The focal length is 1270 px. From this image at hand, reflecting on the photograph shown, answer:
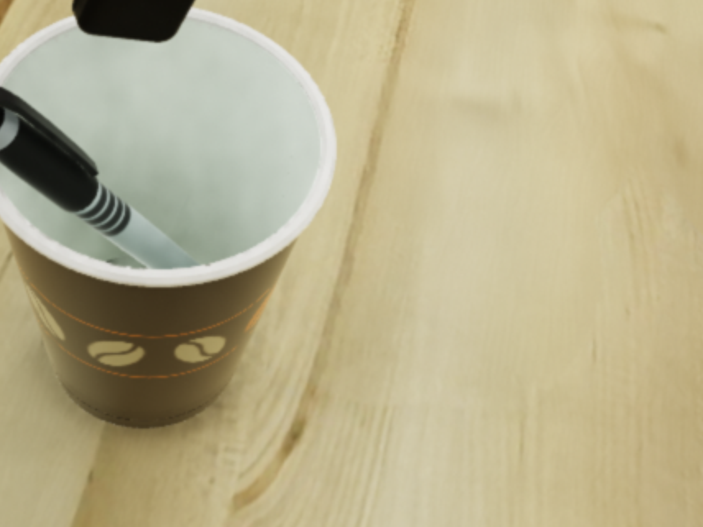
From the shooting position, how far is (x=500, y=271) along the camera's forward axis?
445 millimetres

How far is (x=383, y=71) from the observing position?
0.488 m

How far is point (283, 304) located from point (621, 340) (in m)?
0.117

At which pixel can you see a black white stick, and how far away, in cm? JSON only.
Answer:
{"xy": [140, 233], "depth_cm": 35.4}

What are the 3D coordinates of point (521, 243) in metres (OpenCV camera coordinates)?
(0.061, -0.007, 0.453)

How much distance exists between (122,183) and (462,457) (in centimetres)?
13.6

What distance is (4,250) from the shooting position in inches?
16.47

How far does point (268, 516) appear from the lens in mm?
383

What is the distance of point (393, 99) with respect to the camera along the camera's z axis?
0.481 metres

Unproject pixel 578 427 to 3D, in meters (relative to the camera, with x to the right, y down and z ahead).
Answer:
(0.074, 0.053, 0.415)

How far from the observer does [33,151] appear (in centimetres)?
30.8

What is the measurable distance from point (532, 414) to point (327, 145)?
138 mm

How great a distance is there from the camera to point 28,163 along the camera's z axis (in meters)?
0.309

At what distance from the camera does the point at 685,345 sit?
440 millimetres
